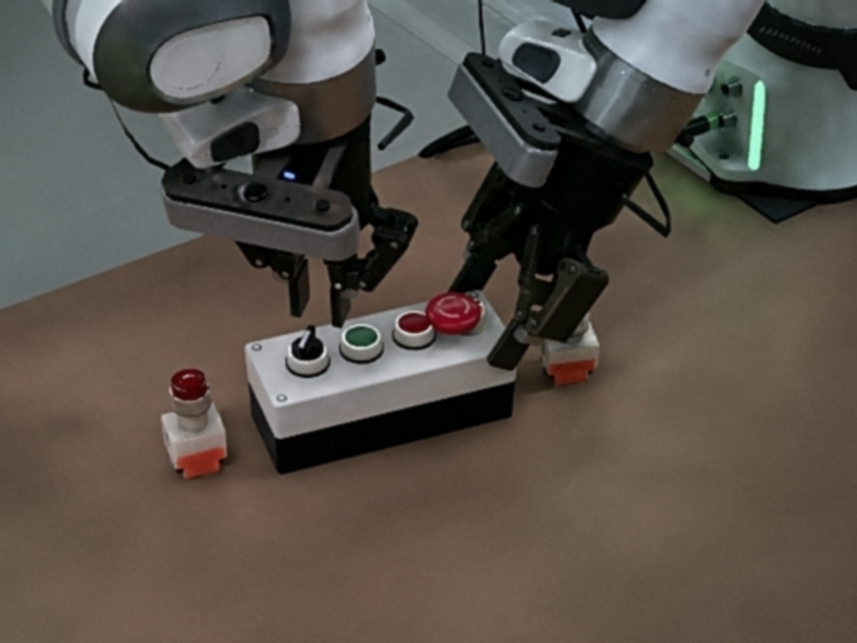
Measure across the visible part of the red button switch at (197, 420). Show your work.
Real size ≈ 4.2 cm
Opposite edges: (162, 432), (219, 414)
Size in pixels = √((219 - 162)² + (432 - 414)²) = 60 px
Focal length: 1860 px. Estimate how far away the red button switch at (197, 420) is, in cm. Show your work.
Depth = focal length · real size / size in pixels = 1860 · 4.2 / 60 = 130.2 cm
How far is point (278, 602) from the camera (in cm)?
120.5
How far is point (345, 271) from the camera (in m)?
1.214
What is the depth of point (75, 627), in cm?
119.5
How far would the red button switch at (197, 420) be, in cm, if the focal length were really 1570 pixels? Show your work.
Depth = focal length · real size / size in pixels = 1570 · 4.2 / 60 = 109.9 cm
